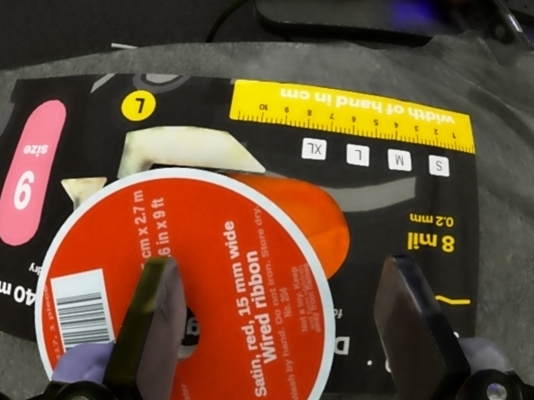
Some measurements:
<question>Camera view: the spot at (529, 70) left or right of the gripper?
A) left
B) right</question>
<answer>B)</answer>
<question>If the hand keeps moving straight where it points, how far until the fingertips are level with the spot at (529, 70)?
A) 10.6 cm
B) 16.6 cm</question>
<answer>B)</answer>
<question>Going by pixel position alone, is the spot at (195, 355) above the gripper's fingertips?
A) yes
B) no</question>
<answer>B)</answer>
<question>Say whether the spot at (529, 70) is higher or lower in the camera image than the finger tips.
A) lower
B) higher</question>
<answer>B)</answer>
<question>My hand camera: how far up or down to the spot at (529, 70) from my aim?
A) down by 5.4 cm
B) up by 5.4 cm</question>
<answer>B)</answer>
